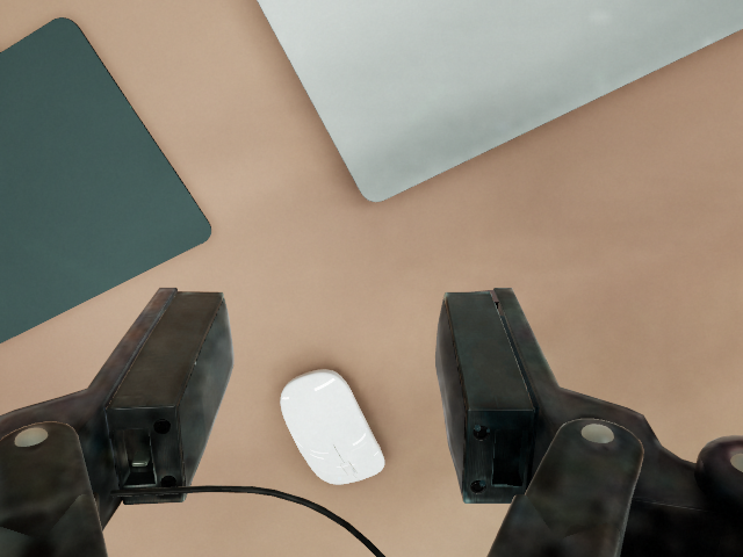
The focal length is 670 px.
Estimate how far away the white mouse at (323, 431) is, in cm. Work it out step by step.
Physical size: about 6.0 cm
Edges: (296, 445), (362, 412)
Size in pixels = sqrt((362 - 296)^2 + (445 - 412)^2) = 74 px
Distance from the camera = focal length * physical size / size in pixels = 670 * 6.0 / 74 = 54.3 cm
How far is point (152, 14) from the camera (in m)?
0.40
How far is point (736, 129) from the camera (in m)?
0.43
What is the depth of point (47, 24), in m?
0.40
